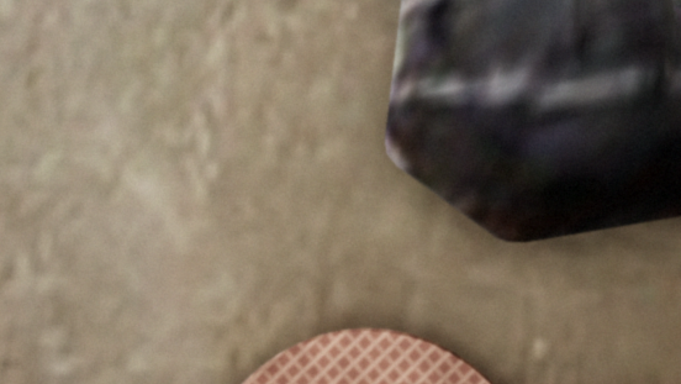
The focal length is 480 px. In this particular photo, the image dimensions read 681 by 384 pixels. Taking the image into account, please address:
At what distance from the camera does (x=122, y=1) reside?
0.105 metres

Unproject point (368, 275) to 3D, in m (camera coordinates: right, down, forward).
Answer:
(0.006, 0.016, 0.094)

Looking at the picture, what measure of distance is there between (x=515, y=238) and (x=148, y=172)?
7.4 cm

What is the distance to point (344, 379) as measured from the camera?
3.51 inches

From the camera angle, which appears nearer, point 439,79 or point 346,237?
point 439,79

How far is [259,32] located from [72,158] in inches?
1.82

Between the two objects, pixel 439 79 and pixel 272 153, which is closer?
pixel 439 79

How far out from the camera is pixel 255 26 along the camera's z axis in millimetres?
102

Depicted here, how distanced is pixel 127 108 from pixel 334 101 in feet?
0.141

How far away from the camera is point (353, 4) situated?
0.101m

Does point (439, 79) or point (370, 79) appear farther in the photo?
point (370, 79)

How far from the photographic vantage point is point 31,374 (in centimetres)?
9.8

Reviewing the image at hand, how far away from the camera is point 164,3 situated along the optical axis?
0.104 metres

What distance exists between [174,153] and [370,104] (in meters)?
0.041

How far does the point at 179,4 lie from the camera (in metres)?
0.104

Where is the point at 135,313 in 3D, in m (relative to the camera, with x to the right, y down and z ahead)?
(-0.040, 0.023, 0.098)

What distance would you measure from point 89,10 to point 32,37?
0.52 inches

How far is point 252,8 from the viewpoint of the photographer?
0.102 metres

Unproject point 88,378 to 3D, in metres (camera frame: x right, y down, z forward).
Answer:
(-0.048, 0.036, 0.097)

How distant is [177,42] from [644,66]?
3.54 inches

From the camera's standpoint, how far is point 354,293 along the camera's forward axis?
0.309ft
